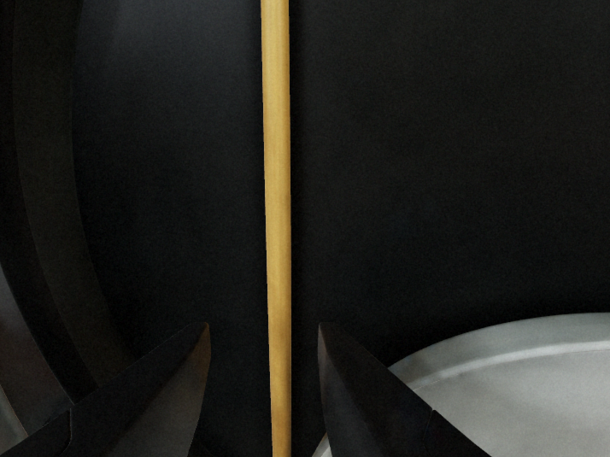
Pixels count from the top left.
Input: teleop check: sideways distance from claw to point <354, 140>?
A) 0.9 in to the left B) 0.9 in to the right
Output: B)
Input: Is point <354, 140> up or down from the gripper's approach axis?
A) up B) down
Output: A)
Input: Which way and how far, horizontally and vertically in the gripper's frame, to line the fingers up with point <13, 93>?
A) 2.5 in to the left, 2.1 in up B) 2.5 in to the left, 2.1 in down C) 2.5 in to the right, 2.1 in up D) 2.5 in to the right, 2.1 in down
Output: A)
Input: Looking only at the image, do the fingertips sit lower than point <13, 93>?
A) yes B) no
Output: A)
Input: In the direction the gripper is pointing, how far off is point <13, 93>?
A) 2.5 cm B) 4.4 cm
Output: A)
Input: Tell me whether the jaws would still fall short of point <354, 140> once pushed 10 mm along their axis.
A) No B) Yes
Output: B)
